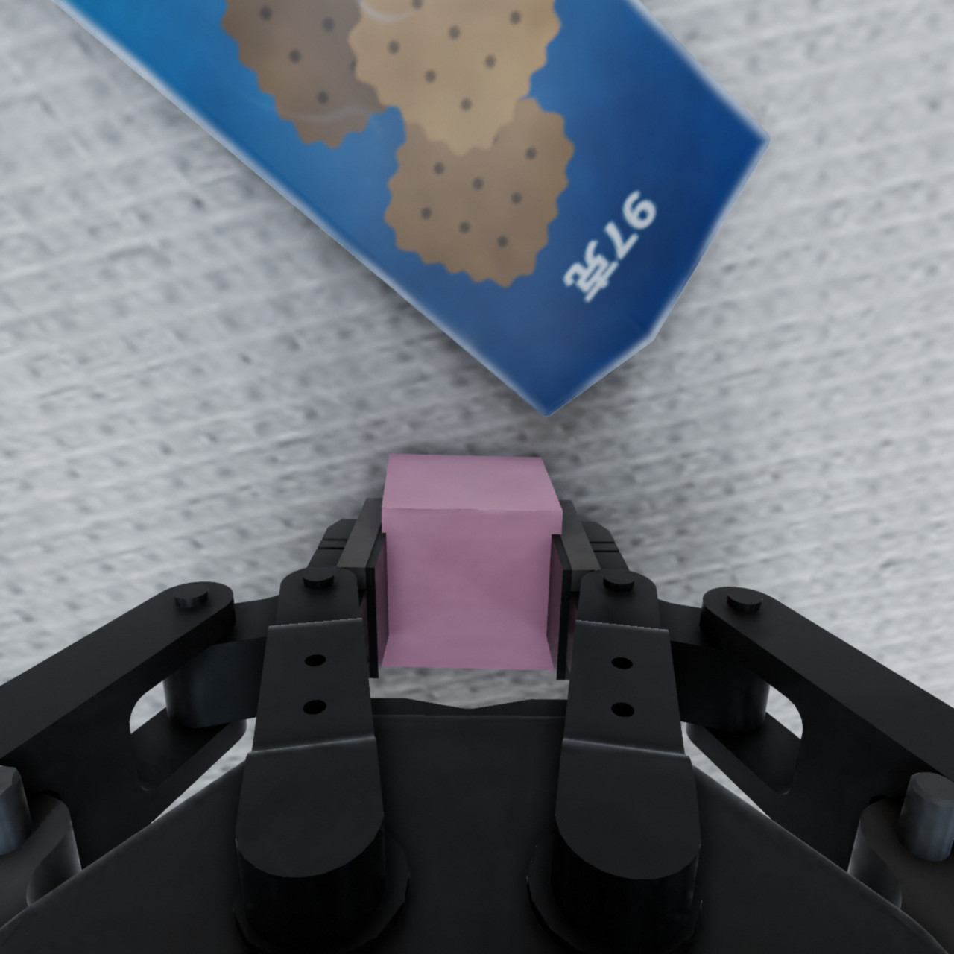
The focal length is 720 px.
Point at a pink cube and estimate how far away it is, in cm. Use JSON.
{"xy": [495, 604], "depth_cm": 14.2}
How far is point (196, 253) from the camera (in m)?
0.150
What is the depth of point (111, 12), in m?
0.099
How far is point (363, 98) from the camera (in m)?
0.103
